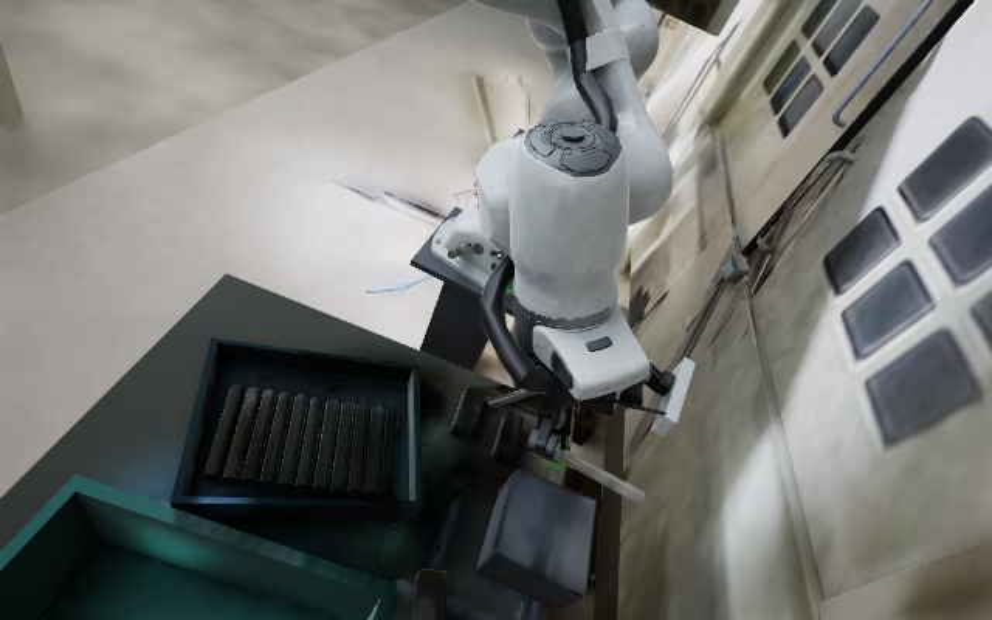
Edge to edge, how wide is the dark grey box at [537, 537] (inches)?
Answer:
5.1
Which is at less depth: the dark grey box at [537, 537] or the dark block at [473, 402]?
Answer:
dark grey box
